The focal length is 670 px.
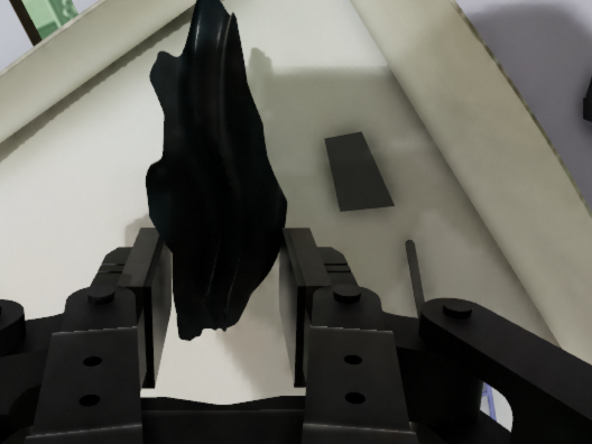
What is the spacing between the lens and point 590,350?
0.277 metres

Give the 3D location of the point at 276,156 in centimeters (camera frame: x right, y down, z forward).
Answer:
(-0.8, -2.6, 26.6)

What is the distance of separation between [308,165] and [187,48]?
135 mm

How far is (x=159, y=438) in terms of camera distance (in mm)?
82

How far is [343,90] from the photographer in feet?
0.852

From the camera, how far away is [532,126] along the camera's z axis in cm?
19.6

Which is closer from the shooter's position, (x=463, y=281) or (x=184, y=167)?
(x=184, y=167)

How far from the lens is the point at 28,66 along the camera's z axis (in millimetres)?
180

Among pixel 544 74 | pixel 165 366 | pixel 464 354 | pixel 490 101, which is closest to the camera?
pixel 464 354

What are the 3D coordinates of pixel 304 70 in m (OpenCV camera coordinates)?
(0.003, -0.059, 0.255)

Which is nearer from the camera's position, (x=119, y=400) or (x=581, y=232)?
(x=119, y=400)

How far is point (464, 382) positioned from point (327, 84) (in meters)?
0.166

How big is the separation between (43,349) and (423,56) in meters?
0.162

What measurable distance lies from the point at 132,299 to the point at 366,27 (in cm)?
17.1

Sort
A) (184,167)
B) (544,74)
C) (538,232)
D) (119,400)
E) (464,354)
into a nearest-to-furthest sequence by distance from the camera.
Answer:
(119,400)
(464,354)
(184,167)
(538,232)
(544,74)

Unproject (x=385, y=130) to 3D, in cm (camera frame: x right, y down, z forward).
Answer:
(3.5, -3.7, 26.7)

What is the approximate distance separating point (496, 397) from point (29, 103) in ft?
0.788

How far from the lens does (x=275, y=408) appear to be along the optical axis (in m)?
0.091

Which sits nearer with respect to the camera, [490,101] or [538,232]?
[490,101]

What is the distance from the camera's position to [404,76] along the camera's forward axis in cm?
25.2

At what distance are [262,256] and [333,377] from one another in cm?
7.4

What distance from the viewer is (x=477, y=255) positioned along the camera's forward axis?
0.955 feet

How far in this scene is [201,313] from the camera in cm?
16.5
